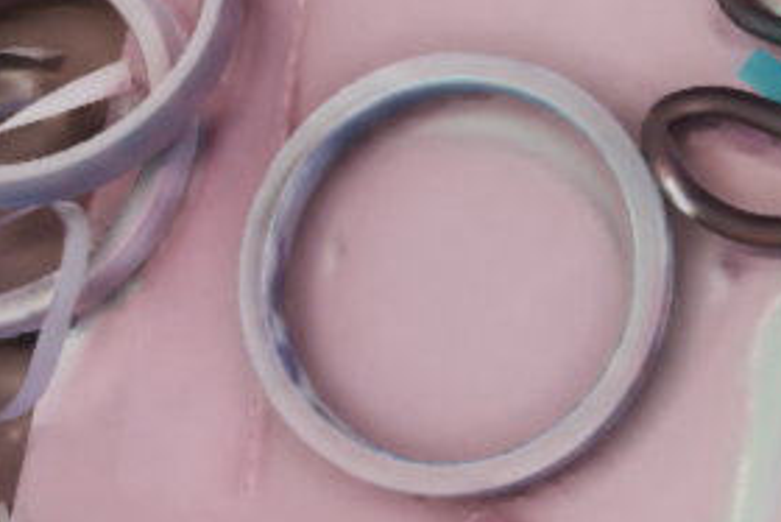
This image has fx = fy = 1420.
Prompt: gripper aperture needed for the pale tape roll at pixel (584,113) (mm)? Answer in a sentence.
Response: For the pale tape roll at pixel (584,113), the width is 89 mm.

